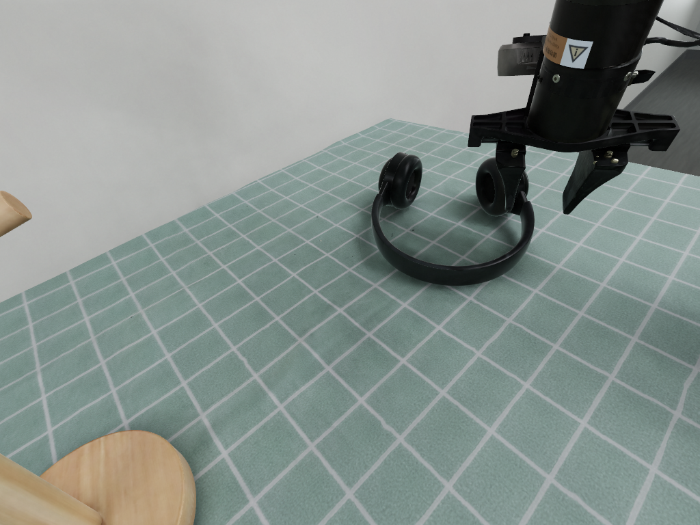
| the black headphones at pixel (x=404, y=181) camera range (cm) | 40.9 |
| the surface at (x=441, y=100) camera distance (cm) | 84.6 |
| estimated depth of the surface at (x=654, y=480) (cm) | 20.3 |
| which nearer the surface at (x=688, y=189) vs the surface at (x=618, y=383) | surface at (x=618, y=383) |
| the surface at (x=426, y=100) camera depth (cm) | 80.3 |
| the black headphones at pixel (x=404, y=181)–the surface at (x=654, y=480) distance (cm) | 32.6 |
